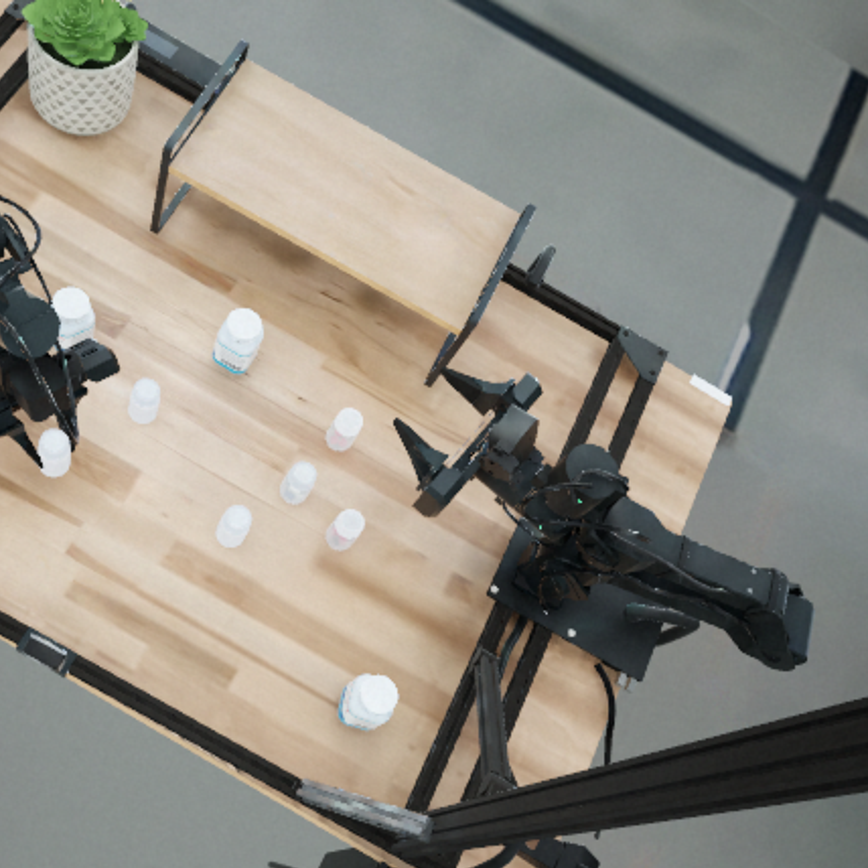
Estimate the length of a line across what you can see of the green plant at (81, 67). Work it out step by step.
Physical size ~ 13.2 cm
Edge pixels: (28, 67), (135, 67)
Size in pixels = 135 - 28 = 107 px
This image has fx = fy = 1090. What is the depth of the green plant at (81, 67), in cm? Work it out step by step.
Distance from the camera = focal length * physical size / size in pixels = 1090 * 13.2 / 107 = 134.5 cm
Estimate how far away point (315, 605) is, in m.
1.27
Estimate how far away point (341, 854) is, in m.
1.78
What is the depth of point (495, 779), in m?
0.98
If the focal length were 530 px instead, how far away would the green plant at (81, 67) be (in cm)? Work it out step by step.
Distance from the camera = focal length * physical size / size in pixels = 530 * 13.2 / 107 = 65.4 cm
